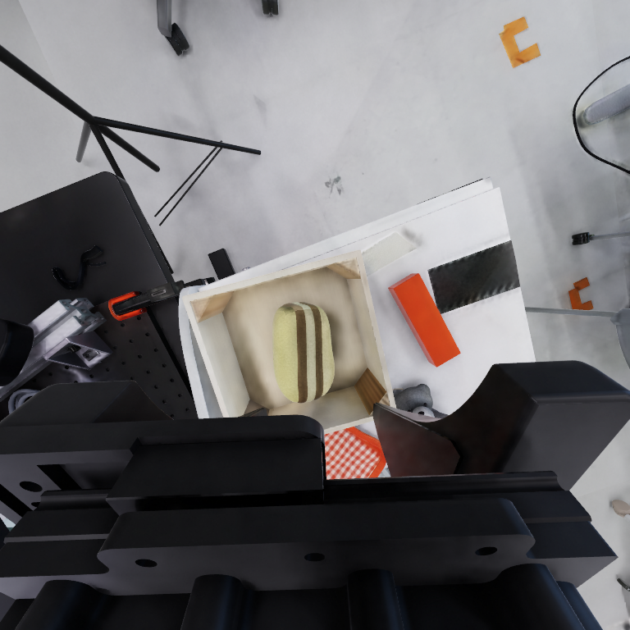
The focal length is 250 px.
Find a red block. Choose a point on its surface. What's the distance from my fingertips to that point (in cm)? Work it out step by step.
Where the fingertips would meet: pixel (319, 411), depth ≈ 15.7 cm
Red block: pixel (411, 296), depth ≈ 23.0 cm
Forward = object depth - fingertip depth = 23.0 - 15.7 = 7.3 cm
Right of the fingertips ≈ 8.7 cm
Down from the fingertips ≈ -7.8 cm
Total distance = sqrt(forward^2 + right^2 + down^2) = sqrt(7.3^2 + 8.7^2 + (-7.8)^2) = 13.8 cm
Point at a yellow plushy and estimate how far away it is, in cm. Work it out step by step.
Location: (301, 333)
Edge pixels: (295, 301), (308, 401)
Apparent size = sqrt((308 - 295)^2 + (401 - 301)^2) = 101 px
Physical size ≈ 8.3 cm
Depth = focal length * physical size / apparent size = 250 * 8.3 / 101 = 20.5 cm
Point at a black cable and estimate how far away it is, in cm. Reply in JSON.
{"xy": [56, 271], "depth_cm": 34.1}
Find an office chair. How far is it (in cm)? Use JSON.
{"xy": [166, 28], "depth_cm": 81.2}
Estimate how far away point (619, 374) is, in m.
1.20
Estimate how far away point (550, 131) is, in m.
1.01
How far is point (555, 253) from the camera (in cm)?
109.1
